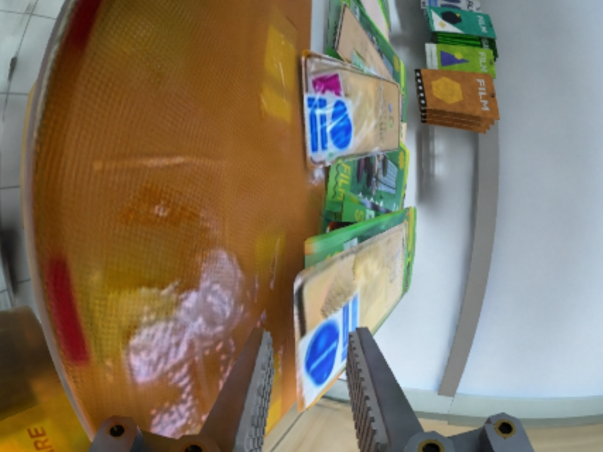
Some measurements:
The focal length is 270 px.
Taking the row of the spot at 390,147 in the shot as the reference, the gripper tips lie below it.
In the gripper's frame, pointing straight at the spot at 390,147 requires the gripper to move up.
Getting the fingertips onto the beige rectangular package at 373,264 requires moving 39 millimetres right, 17 millimetres up and 67 millimetres forward.
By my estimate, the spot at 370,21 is 211 millimetres from the camera.
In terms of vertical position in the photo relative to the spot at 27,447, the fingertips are further up.
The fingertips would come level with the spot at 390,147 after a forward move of 181 millimetres.
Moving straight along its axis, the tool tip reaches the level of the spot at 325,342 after 20 millimetres.
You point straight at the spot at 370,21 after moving 64 millimetres right and 240 millimetres up.
